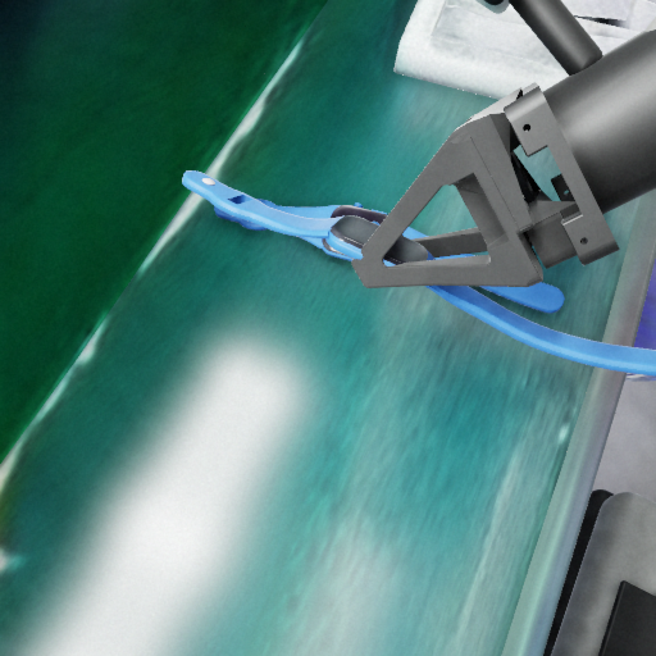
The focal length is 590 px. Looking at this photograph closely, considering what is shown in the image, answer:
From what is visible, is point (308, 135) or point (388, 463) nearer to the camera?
point (388, 463)

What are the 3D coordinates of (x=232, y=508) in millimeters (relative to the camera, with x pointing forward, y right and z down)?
(352, -57, 107)

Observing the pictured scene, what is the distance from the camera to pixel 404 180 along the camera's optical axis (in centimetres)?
44.6

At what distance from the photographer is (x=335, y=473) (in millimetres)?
359

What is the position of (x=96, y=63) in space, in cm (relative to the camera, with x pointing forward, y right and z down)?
(50.2, -19.6, -22.4)

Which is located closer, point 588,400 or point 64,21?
point 588,400

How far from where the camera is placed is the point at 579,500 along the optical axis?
0.351 meters

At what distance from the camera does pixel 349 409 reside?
1.231ft

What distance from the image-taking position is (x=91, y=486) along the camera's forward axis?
0.358 meters

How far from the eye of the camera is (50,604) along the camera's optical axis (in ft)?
1.090

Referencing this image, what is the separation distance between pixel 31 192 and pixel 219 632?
0.339 meters

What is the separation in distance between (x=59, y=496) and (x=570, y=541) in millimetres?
302

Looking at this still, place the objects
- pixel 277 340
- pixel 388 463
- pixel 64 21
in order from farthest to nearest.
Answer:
pixel 64 21 → pixel 277 340 → pixel 388 463

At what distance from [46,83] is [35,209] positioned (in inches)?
4.98

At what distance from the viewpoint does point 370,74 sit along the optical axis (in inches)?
19.29

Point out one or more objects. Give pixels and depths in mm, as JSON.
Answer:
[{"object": "blue strap watch", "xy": [600, 352], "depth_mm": 268}]

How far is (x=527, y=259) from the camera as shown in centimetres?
22.8

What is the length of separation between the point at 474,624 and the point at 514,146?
25.1 centimetres
